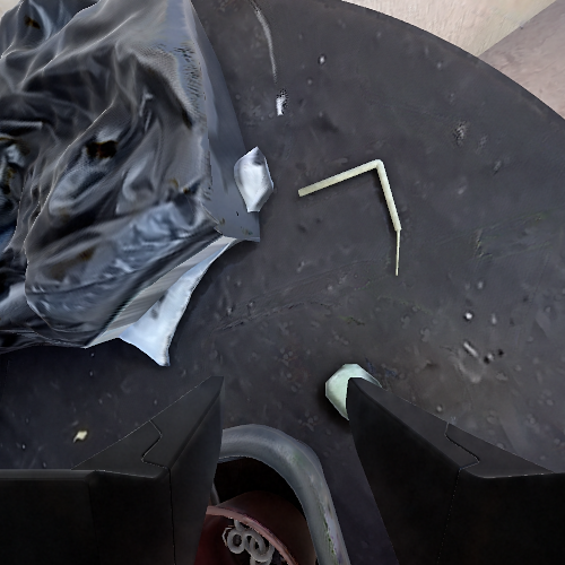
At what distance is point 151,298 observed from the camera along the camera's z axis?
10.26 inches

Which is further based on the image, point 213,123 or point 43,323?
point 43,323

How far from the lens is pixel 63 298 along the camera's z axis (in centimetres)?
20.7

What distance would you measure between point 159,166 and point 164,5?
0.402ft

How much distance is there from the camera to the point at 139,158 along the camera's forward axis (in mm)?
204

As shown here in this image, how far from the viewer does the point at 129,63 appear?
0.213m

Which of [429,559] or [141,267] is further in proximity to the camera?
[141,267]

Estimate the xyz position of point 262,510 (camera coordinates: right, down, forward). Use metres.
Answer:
(-0.012, 0.135, 0.198)

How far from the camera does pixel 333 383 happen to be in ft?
0.783

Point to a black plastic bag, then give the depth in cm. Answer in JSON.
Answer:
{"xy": [96, 206], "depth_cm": 20.7}

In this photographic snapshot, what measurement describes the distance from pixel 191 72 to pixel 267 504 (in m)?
0.259

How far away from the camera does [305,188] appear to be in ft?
0.911

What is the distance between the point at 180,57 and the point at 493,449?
235 mm

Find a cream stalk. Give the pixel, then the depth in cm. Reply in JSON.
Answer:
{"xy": [391, 206], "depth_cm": 25.8}

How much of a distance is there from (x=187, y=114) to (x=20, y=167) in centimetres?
17.5

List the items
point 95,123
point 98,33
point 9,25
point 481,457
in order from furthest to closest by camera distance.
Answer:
point 9,25
point 98,33
point 95,123
point 481,457

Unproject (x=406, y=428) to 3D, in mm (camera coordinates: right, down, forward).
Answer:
(26, 31, 73)

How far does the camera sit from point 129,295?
0.748 feet

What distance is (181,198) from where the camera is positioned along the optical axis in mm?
195
